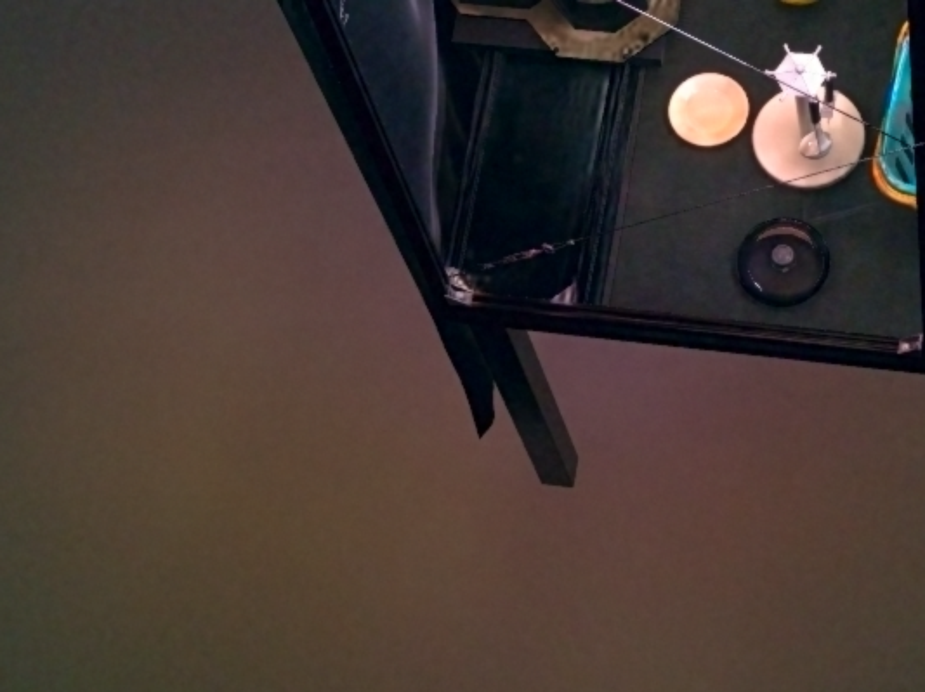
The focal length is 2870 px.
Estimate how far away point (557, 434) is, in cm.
408.1
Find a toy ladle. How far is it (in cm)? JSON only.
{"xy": [821, 137], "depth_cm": 348.3}
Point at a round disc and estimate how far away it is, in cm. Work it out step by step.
Pixel: (717, 120)
Edge pixels: (668, 109), (747, 109)
Apparent size = 747 - 668 = 79 px
Physical size ≈ 10.0 cm
Distance = focal length × physical size / apparent size = 2870 × 10.0 / 79 = 363.3 cm
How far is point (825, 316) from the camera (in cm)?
349.8
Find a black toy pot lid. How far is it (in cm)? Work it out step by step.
Pixel: (792, 261)
Edge pixels: (734, 261), (831, 261)
Apparent size = 831 - 734 = 97 px
Physical size ≈ 11.8 cm
Distance = focal length × physical size / apparent size = 2870 × 11.8 / 97 = 349.1 cm
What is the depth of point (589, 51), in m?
3.614
